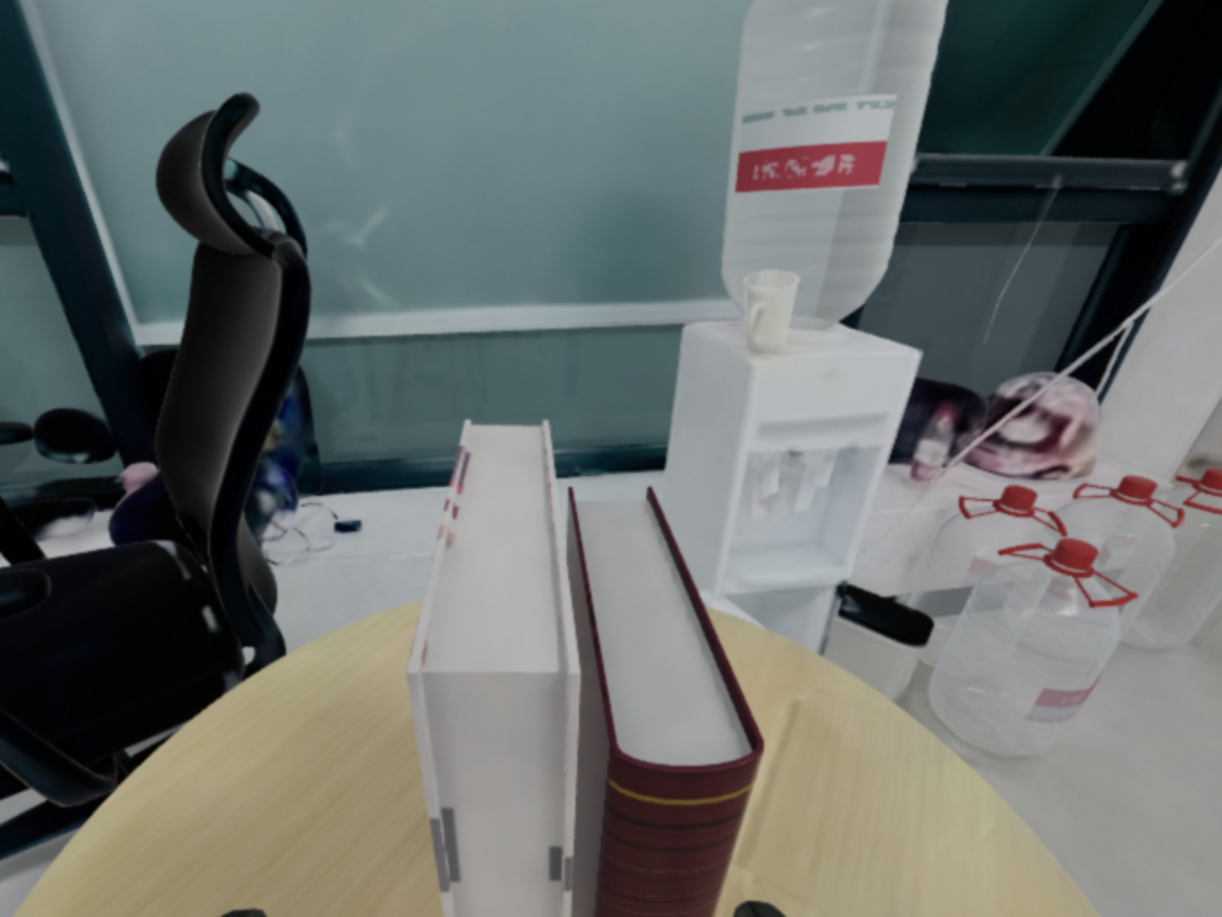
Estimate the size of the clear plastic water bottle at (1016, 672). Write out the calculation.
Actual size: about 47.5 cm
Opposite edges: (980, 746), (1083, 540)
Size in pixels = sqrt((1083 - 980)^2 + (746 - 540)^2) = 230 px
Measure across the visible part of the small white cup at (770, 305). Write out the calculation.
Actual size: about 12.7 cm
Opposite edges: (770, 270), (770, 353)
Size in pixels = 353 - 270 = 83 px
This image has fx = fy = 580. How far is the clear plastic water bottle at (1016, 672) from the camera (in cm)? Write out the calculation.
Depth = focal length * actual size / size in pixels = 580 * 47.5 / 230 = 119.8 cm
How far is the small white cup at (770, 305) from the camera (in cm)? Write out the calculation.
Depth = focal length * actual size / size in pixels = 580 * 12.7 / 83 = 88.7 cm
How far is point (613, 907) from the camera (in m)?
0.184
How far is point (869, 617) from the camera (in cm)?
137.0
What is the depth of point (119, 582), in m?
0.968
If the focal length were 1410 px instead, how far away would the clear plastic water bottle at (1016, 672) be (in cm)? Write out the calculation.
Depth = focal length * actual size / size in pixels = 1410 * 47.5 / 230 = 291.2 cm
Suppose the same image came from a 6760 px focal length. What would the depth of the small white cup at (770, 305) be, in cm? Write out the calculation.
Depth = focal length * actual size / size in pixels = 6760 * 12.7 / 83 = 1034.4 cm
